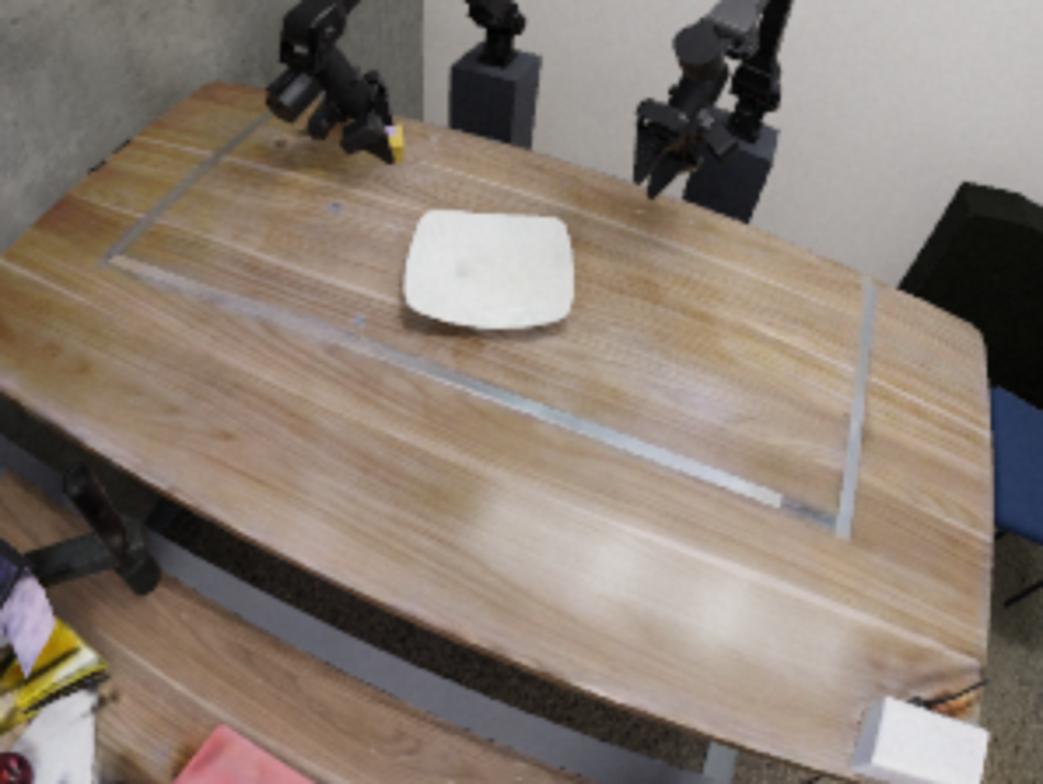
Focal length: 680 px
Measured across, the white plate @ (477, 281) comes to 212 millimeters.
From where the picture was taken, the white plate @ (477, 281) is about 837 millimeters away.
